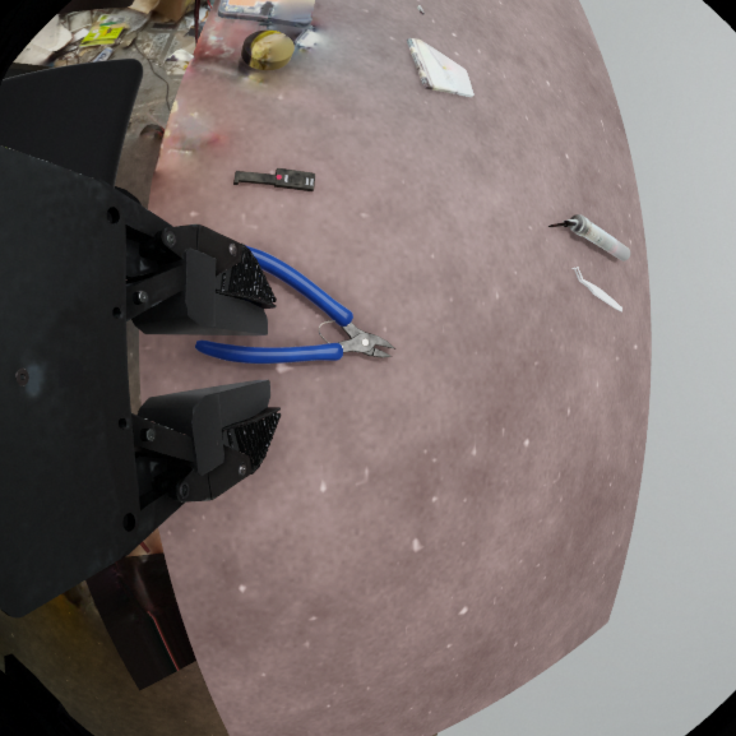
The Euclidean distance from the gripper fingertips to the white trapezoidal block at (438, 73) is 29.2 centimeters.
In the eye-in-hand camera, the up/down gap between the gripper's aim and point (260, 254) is 6.0 centimeters up.
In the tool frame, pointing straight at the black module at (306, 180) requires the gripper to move up.
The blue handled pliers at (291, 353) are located 2.3 centimeters from the end effector's fingertips.
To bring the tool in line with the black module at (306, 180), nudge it right.
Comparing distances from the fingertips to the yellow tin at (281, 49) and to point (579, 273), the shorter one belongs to the yellow tin.
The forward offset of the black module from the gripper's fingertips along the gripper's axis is 3.3 centimeters.
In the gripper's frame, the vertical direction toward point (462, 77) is up.
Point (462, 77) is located 31.3 centimeters from the end effector's fingertips.
